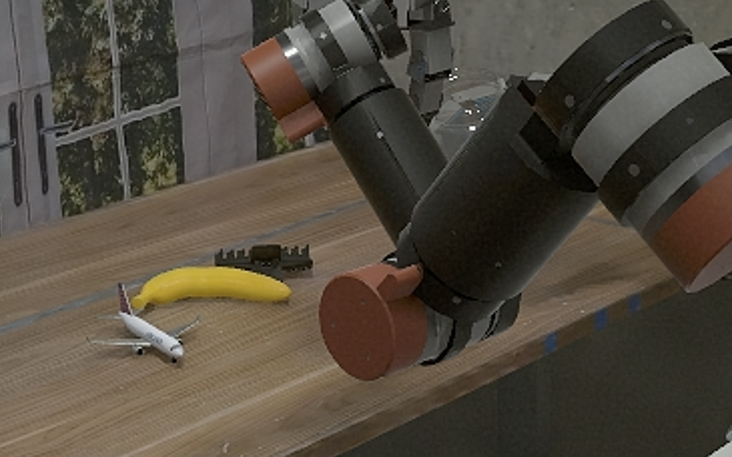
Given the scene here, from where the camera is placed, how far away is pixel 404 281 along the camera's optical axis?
159.0cm

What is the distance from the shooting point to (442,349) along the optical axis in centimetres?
166.1

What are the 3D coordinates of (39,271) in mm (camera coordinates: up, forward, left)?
(-50, 2383, 375)

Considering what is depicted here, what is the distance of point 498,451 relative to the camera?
296.0 cm

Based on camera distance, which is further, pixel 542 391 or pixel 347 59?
pixel 542 391

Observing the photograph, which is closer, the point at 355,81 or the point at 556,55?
the point at 355,81

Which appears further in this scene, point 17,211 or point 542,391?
point 542,391

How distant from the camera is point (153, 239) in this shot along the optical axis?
2.51 metres

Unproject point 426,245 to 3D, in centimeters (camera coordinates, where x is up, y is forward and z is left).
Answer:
(-1.3, 158.5, -4.6)

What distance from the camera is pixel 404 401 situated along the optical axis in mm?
1963

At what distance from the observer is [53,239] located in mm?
2513

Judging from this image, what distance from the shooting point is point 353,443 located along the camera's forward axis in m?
1.91

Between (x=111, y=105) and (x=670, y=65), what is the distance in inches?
53.13

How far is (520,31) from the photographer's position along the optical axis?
2.87 metres

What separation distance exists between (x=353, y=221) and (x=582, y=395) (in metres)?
0.53

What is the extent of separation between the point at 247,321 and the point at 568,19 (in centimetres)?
83.1

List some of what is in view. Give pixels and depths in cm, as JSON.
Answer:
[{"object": "toy airplane", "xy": [171, 341], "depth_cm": 206.3}, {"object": "banana", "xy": [197, 279], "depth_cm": 226.3}]

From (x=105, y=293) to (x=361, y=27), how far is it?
0.63 m
